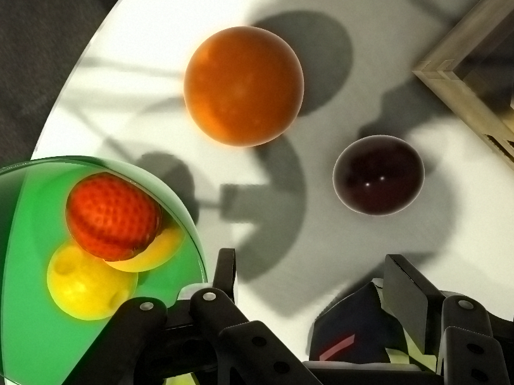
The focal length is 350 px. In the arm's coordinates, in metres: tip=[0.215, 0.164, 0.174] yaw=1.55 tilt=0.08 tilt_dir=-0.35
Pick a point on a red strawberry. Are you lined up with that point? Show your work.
Red strawberry: pixel (136, 217)
Where the gripper would land: (286, 188)
Error right in the image: about -0.083 m
Error up in the image: about 0.013 m, ignoring height (the point only appears below the landing spot because of the viewpoint)
Image right, in the arm's axes = (cos(yaw), sin(yaw)) = (cos(1.55), sin(1.55)) = (0.021, 1.000)
Image up, in the arm's axes = (-sin(yaw), cos(yaw)) = (-1.000, 0.021)
Move = error right * image right + error up * image up = -0.083 * (0.021, 1.000) + 0.013 * (-1.000, 0.021) = (-0.015, -0.083) m
Goal = tip + move = (0.215, 0.164) + (-0.015, -0.083) = (0.200, 0.081) m
Length of the move = sqrt((-0.015)^2 + (-0.083)^2) = 0.084 m
Lined up (within 0.02 m)? 0.084 >= 0.02, so no
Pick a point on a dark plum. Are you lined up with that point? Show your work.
Dark plum: pixel (369, 177)
Where the gripper would land: (286, 188)
Error right in the image: about 0.043 m
Error up in the image: about 0.025 m
Image right, in the arm's axes = (cos(yaw), sin(yaw)) = (cos(1.55), sin(1.55)) = (0.021, 1.000)
Image up, in the arm's axes = (-sin(yaw), cos(yaw)) = (-1.000, 0.021)
Move = error right * image right + error up * image up = 0.043 * (0.021, 1.000) + 0.025 * (-1.000, 0.021) = (-0.024, 0.044) m
Goal = tip + move = (0.215, 0.164) + (-0.024, 0.044) = (0.191, 0.208) m
Length of the move = sqrt((-0.024)^2 + 0.044^2) = 0.050 m
Lined up (within 0.02 m)? 0.050 >= 0.02, so no
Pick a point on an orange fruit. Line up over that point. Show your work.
Orange fruit: pixel (267, 79)
Where the gripper would land: (286, 188)
Error right in the image: about -0.021 m
Error up in the image: about 0.082 m
Image right, in the arm's axes = (cos(yaw), sin(yaw)) = (cos(1.55), sin(1.55)) = (0.021, 1.000)
Image up, in the arm's axes = (-sin(yaw), cos(yaw)) = (-1.000, 0.021)
Move = error right * image right + error up * image up = -0.021 * (0.021, 1.000) + 0.082 * (-1.000, 0.021) = (-0.082, -0.019) m
Goal = tip + move = (0.215, 0.164) + (-0.082, -0.019) = (0.133, 0.145) m
Length of the move = sqrt((-0.082)^2 + (-0.019)^2) = 0.084 m
Lined up to begin with (within 0.02 m)? 0.084 >= 0.02, so no
